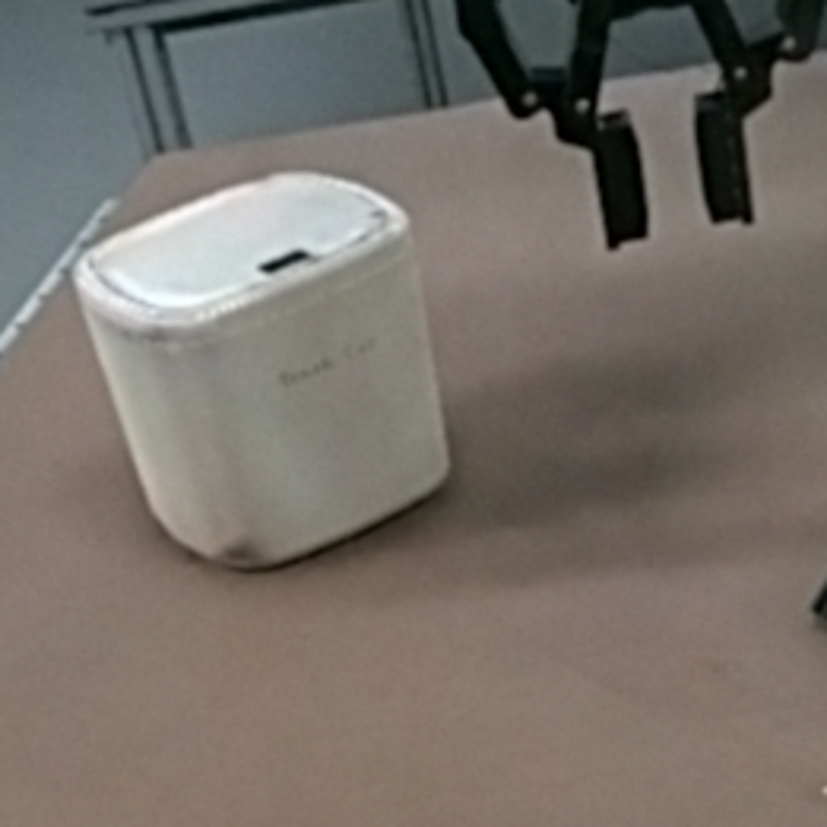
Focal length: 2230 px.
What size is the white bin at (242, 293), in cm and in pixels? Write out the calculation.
Physical size ≈ 17.3 cm
Edges: (220, 193), (341, 544)
Apparent size = √((341 - 220)² + (544 - 193)²) = 371 px
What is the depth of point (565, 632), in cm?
88.5
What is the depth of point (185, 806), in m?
0.847
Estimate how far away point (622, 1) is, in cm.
78.4
